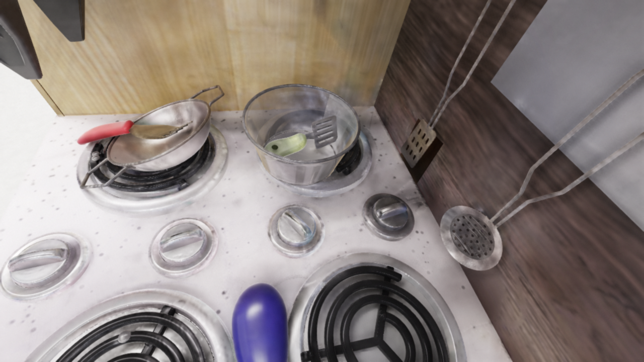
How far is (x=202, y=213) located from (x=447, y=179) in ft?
0.760

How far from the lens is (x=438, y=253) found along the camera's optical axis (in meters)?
0.256

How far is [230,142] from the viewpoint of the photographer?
12.04 inches

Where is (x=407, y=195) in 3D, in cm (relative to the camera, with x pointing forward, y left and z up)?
(29.4, -9.3, -1.6)

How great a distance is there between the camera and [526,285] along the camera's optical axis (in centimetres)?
19.0

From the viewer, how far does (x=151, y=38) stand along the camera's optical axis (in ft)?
0.839

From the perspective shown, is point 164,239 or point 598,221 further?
point 164,239

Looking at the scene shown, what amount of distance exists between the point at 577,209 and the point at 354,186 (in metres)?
0.175

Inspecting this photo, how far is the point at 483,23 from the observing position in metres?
0.202

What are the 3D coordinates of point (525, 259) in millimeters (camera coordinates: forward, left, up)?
(189, -143, -55)

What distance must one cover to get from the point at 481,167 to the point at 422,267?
0.101 m

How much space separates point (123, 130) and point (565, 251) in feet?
1.104

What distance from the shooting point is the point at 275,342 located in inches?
6.52

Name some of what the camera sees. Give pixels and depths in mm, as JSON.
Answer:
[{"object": "purple eggplant", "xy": [262, 326], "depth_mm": 166}, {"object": "dial", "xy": [44, 256], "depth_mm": 189}, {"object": "metal slotted spatula", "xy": [427, 132], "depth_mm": 256}, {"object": "silver round skimmer", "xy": [455, 248], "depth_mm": 233}, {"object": "silver metal bowl", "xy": [184, 141], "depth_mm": 212}]

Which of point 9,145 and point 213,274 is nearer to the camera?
point 213,274

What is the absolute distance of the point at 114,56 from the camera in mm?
260

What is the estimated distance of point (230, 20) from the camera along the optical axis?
0.259 metres

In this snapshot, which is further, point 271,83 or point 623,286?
point 271,83
